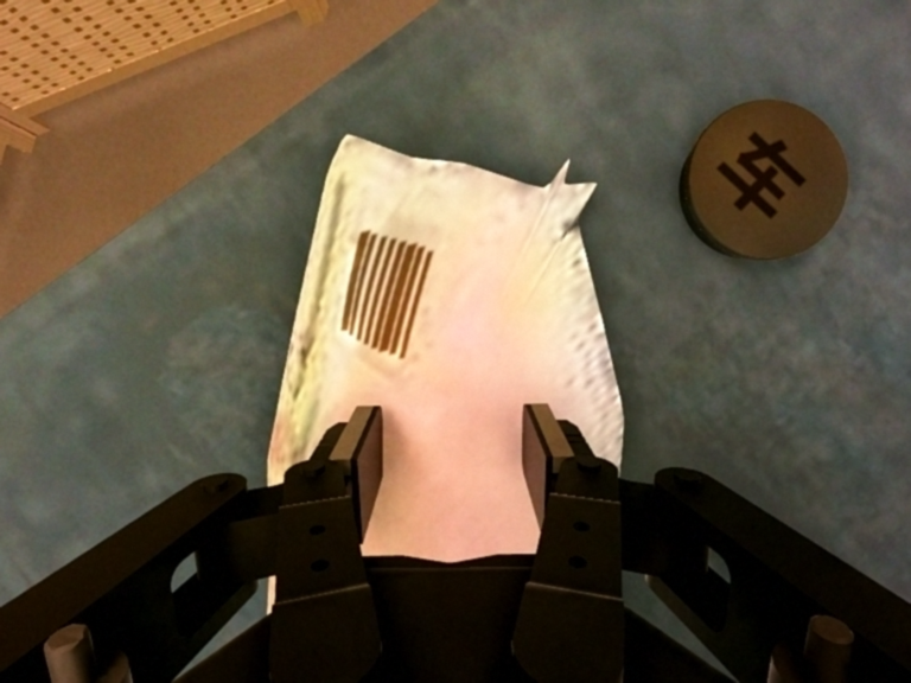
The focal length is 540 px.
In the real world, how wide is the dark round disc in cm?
5.4
